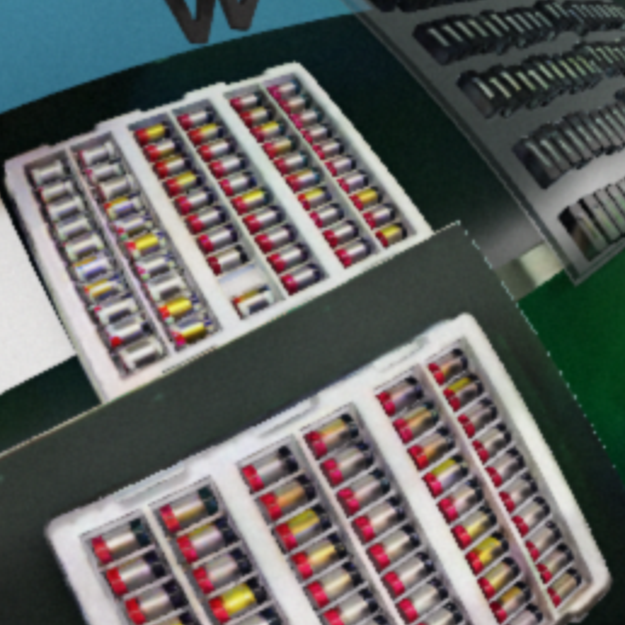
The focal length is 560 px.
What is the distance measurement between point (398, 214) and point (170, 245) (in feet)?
0.744

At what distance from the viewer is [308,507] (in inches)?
13.93

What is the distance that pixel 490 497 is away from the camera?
15.03 inches

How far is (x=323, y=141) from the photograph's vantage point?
0.568 meters

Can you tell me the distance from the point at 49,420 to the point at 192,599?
19.5 centimetres

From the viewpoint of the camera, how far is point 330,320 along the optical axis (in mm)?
424

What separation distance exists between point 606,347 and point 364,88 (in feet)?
1.362

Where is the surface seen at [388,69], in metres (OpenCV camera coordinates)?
(0.105, -0.307, 0.662)

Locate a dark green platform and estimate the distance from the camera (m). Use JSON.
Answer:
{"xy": [374, 308], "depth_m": 0.438}

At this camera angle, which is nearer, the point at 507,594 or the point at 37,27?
the point at 507,594

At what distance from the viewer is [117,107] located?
0.536 meters

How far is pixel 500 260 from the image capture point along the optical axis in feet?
1.916

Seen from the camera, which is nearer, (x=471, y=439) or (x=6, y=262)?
(x=471, y=439)

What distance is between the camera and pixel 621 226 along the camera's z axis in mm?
621

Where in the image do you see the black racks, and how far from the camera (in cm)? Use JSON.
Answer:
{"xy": [466, 32], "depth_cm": 69.3}

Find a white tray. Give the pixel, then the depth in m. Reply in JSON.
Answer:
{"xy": [526, 439], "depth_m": 0.402}

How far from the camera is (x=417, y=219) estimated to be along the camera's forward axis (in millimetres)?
544

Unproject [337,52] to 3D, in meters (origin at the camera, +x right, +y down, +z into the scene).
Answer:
(0.040, -0.326, 0.651)

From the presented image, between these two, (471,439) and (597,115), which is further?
(597,115)

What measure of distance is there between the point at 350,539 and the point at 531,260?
393 mm
